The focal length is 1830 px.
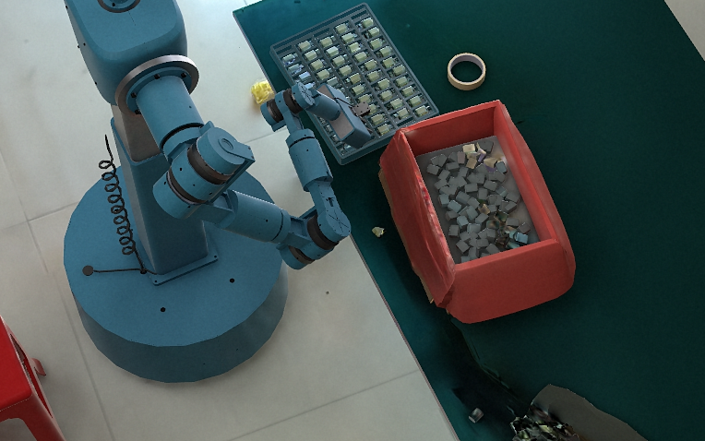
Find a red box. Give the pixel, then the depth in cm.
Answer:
(449, 174), 400.2 cm

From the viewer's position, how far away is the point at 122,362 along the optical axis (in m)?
4.663

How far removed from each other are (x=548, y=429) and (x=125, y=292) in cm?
123.6

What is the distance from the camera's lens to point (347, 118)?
4035 millimetres

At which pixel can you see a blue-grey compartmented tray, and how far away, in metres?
[285,44], 4.331 metres

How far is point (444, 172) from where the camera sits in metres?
4.002

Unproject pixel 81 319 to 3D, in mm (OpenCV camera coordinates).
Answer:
(-695, 255, 4711)

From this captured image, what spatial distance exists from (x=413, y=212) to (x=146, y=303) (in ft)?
2.977

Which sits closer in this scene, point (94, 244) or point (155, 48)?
point (155, 48)

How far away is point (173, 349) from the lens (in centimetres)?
450.5

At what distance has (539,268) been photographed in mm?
3851

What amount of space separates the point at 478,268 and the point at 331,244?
1.019 ft

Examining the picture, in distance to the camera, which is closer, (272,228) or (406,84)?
(272,228)

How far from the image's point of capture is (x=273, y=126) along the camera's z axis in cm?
394.3

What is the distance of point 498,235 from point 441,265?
168mm

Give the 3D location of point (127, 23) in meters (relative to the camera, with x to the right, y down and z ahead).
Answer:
(-0.444, -0.389, 3.626)

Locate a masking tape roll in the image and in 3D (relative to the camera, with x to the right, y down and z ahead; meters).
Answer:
(460, 84), at (0.252, -0.316, 4.260)

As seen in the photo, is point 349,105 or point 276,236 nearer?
point 276,236

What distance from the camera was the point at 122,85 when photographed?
11.873 feet

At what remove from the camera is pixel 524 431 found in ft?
12.624
